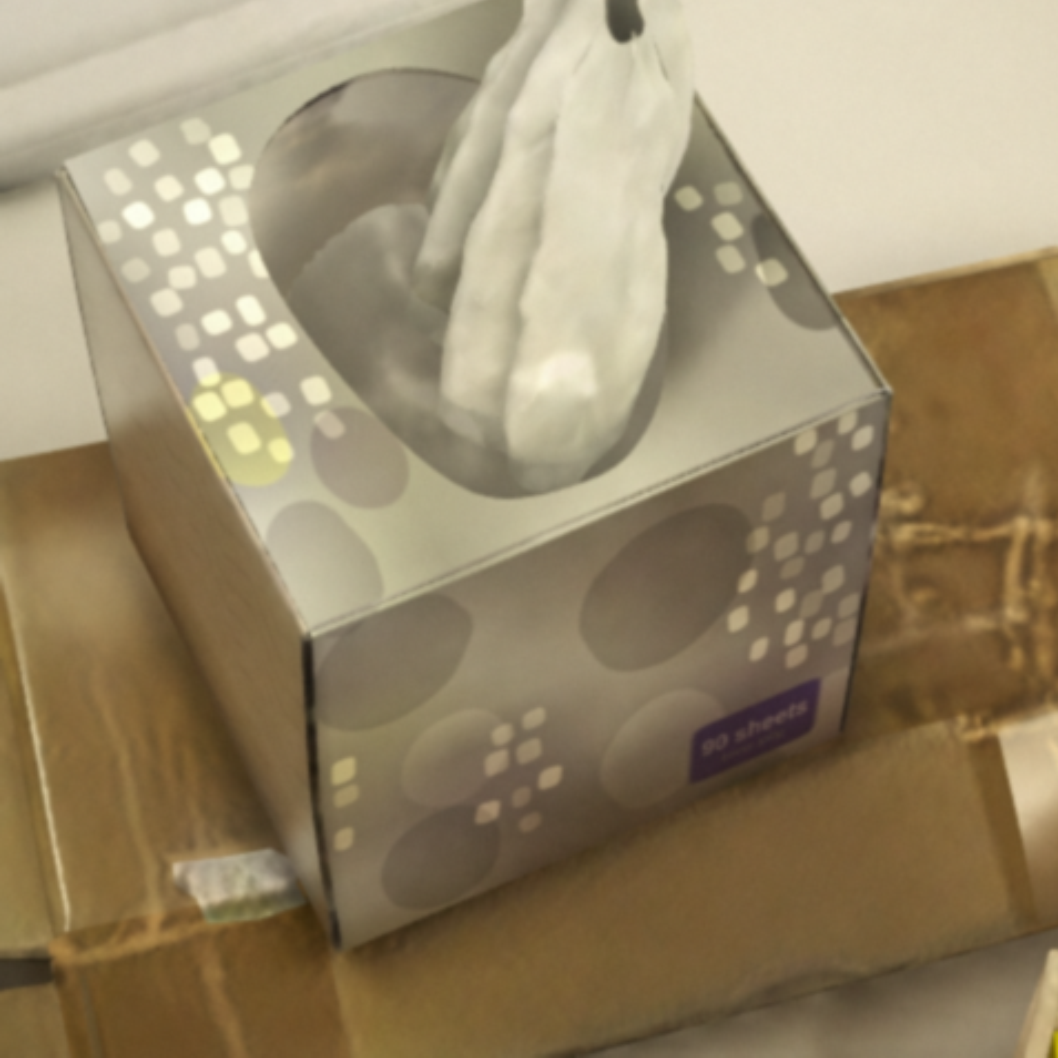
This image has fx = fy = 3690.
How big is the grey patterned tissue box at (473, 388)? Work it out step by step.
Physical size ≈ 16.6 cm
Edge pixels: (314, 64), (680, 807)
Size in pixels = √((680 - 314)² + (807 - 64)²) = 828 px
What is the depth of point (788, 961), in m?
0.746
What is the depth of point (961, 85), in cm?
91.3
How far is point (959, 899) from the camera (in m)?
0.752
